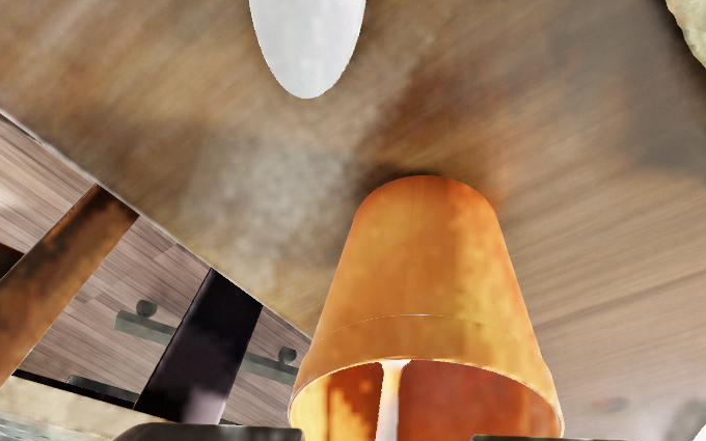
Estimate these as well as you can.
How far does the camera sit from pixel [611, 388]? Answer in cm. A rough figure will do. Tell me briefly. Pixel [611, 388] is at a depth of 25 cm.
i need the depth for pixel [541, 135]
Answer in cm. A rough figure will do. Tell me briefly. The range from the camera to pixel [541, 135] is 15 cm.
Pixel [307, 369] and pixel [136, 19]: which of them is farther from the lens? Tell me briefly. Ranking pixel [307, 369] and pixel [136, 19] by depth, the farther comes out as pixel [136, 19].
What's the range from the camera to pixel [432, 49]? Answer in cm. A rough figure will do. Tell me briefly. Pixel [432, 49] sits 14 cm from the camera.
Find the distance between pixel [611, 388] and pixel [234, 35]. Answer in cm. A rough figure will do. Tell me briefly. The Euclidean distance from pixel [611, 388] to pixel [234, 35] measures 27 cm.
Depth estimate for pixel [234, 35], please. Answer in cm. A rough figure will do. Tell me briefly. Pixel [234, 35] appears at a camera distance of 14 cm.
